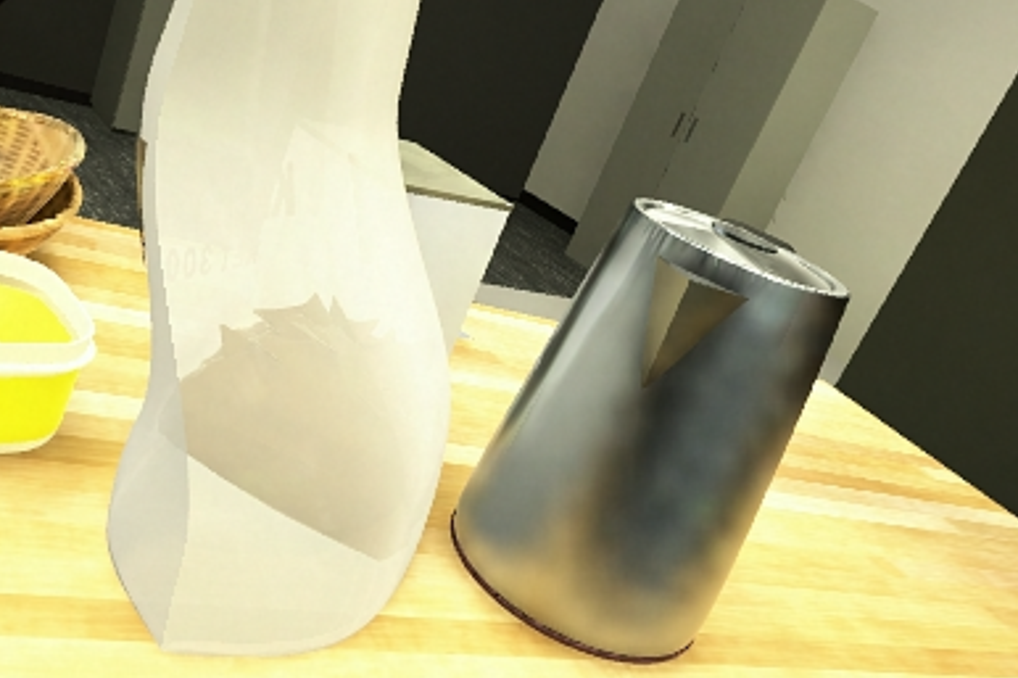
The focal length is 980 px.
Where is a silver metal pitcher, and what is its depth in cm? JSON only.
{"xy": [631, 431], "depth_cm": 48.2}
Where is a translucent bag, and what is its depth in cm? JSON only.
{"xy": [262, 56], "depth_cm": 38.5}
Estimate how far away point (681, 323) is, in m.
0.455
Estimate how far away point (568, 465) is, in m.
0.501
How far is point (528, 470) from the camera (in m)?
0.518
